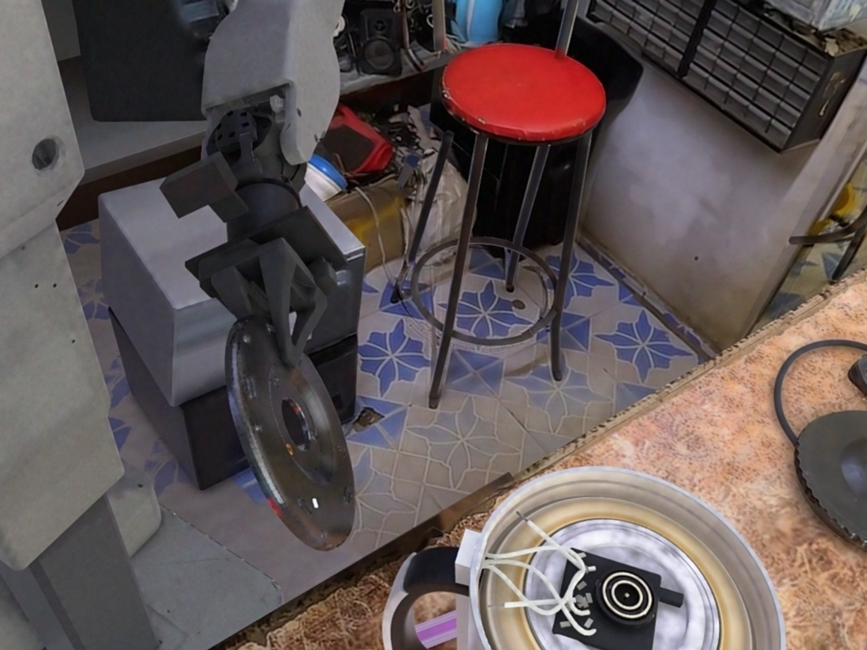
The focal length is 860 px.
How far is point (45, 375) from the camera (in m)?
0.829
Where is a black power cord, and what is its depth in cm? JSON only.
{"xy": [800, 351], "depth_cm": 84.9}
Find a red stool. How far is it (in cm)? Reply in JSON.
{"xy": [545, 117], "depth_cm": 159.4}
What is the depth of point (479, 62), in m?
1.698
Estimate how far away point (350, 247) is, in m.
1.617
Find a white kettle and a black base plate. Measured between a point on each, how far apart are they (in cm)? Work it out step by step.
White kettle: pixel (594, 579), depth: about 46.0 cm
Black base plate: pixel (310, 485), depth: about 54.0 cm
Offset across the image: about 16.4 cm
Depth offset = 54.0 - 46.0 = 8.0 cm
Total distance = sqrt(offset across the image^2 + depth offset^2) = sqrt(16.4^2 + 8.0^2) = 18.2 cm
